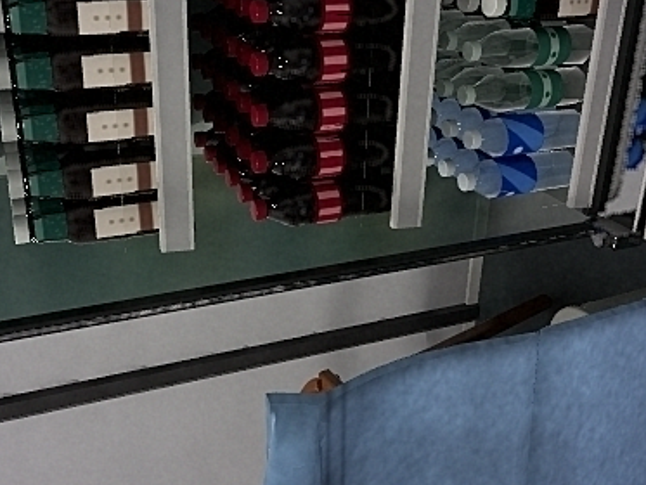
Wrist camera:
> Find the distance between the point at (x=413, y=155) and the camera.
It's 111.2 cm away.
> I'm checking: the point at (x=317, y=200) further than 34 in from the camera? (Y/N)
Y.
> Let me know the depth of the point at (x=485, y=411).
21.3 cm or so.
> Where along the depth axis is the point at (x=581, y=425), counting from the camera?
Roughly 23.4 cm.
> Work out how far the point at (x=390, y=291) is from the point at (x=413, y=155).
Best guess: 103.0 cm.
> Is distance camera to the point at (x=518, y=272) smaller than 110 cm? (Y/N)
N.
